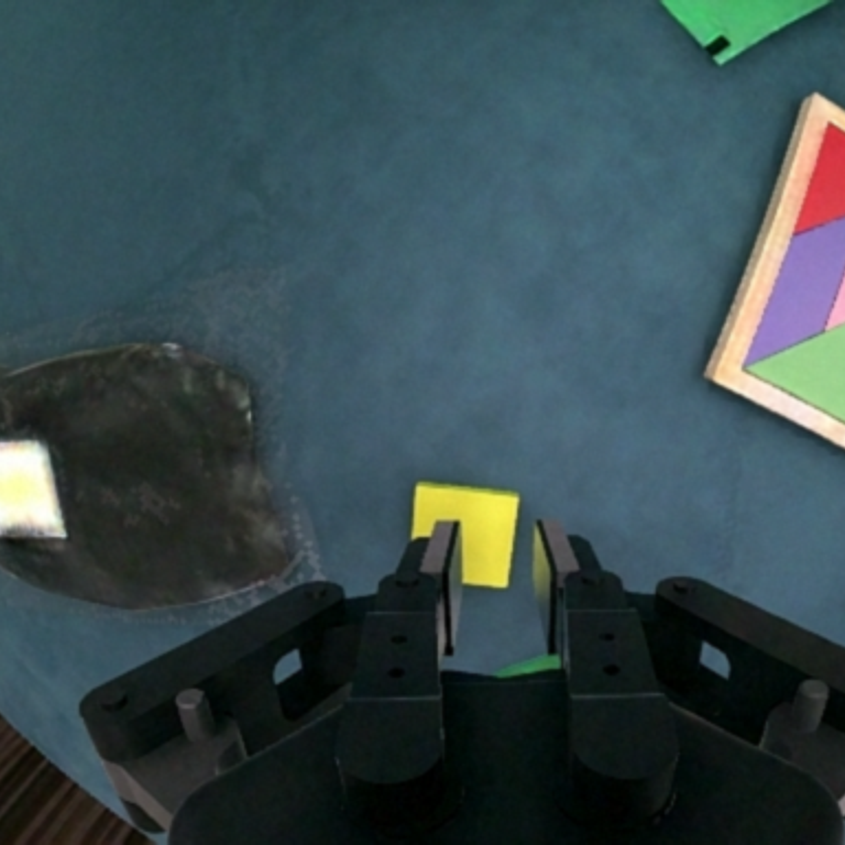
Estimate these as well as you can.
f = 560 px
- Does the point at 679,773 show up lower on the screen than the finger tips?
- Yes.
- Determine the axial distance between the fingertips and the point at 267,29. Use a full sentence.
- The remaining forward travel before the fingers are even with the point at 267,29 is 1.7 in.
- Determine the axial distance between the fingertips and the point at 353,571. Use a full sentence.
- The remaining forward travel before the fingers are even with the point at 353,571 is 1.9 in.
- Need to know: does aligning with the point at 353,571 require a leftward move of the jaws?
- yes
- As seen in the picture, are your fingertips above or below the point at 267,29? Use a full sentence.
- The fingertips appear below the point at 267,29 in the picture.
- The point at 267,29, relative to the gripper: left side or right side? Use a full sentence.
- The point at 267,29 is positioned to the gripper's left.
